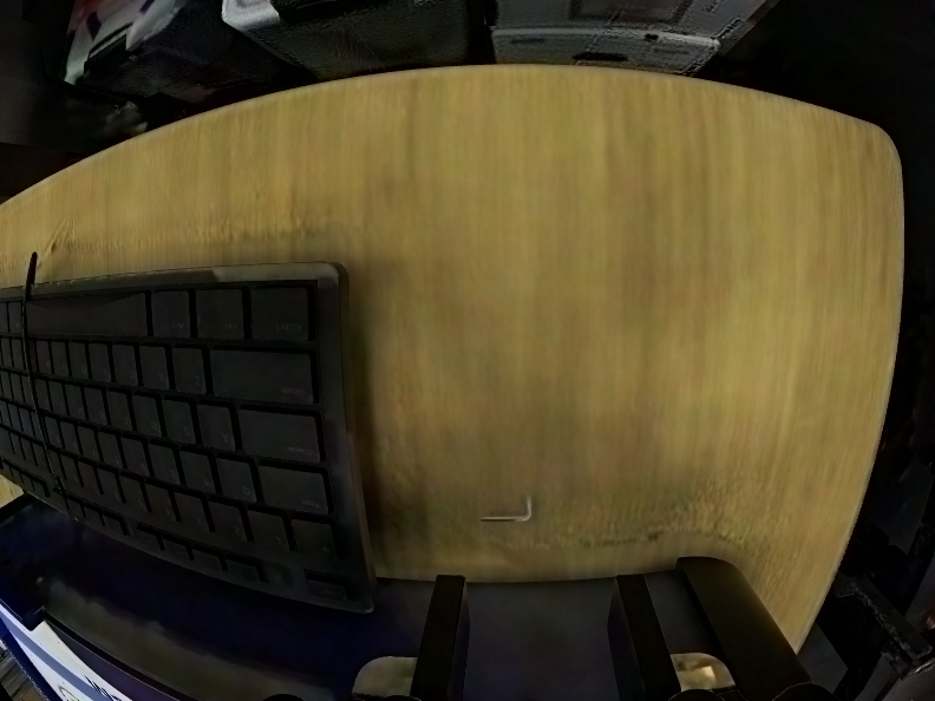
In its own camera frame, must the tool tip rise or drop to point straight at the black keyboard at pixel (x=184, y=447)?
Up
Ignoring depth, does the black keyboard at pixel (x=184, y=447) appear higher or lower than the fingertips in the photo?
Higher
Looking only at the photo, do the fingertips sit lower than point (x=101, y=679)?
No
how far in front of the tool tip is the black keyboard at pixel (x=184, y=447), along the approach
2.8cm
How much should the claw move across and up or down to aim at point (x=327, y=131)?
Left 7.3cm, then up 13.1cm
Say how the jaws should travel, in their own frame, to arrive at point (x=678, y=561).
Right 6.2cm, then down 4.1cm, then forward 5.9cm
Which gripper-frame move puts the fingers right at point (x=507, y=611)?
Left 1.1cm, then down 4.7cm, then forward 4.0cm
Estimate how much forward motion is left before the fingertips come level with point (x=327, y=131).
5.9cm
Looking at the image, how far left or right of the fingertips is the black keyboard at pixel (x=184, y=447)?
Left 12.7cm
